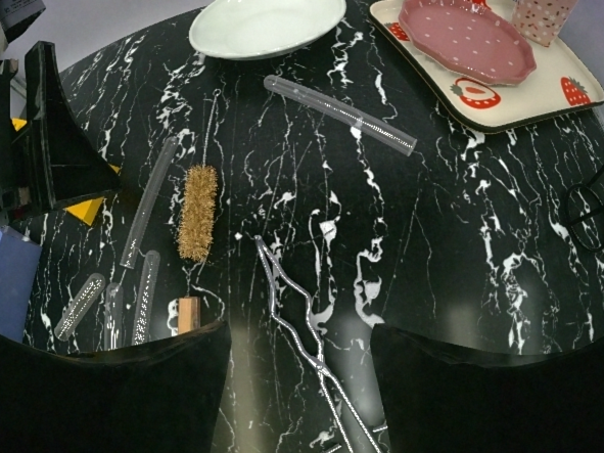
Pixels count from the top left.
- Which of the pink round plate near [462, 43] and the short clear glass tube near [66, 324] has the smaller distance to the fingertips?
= short clear glass tube
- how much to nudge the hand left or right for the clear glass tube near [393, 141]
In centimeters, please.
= right: 8.4
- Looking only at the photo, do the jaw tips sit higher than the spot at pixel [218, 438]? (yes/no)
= Yes.
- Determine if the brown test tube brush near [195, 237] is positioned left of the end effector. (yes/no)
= Yes.
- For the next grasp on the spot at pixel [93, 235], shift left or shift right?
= left
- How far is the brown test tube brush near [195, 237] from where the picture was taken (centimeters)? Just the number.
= 24.4
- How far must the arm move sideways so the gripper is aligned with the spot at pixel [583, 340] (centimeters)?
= right: 28.6
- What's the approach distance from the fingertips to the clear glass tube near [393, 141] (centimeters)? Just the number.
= 18.2
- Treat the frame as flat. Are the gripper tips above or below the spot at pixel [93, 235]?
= Below.
